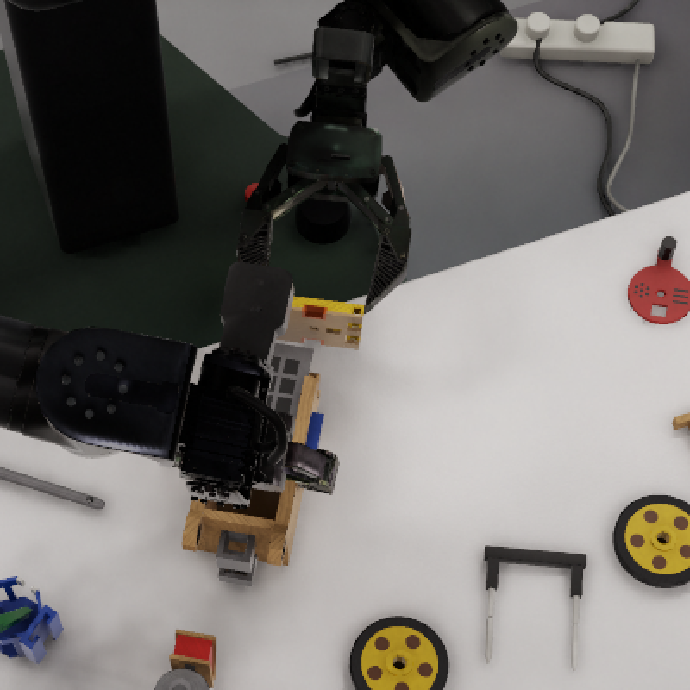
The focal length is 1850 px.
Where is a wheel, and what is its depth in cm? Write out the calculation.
Pixel: (632, 552)
Edge pixels: (662, 495), (662, 588)
Apparent size = 588 − 495 = 93 px
Actual size ≈ 8.0 cm
Distance from the camera = focal length × actual size / apparent size = 1850 × 8.0 / 93 = 159.1 cm
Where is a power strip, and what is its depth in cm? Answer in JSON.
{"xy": [547, 38], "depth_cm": 267.0}
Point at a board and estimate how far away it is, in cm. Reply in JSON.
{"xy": [316, 313], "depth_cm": 153.5}
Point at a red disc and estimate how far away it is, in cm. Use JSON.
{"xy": [639, 292], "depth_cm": 164.3}
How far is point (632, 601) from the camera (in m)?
1.521
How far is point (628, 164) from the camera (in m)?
2.617
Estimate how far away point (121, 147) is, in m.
2.056
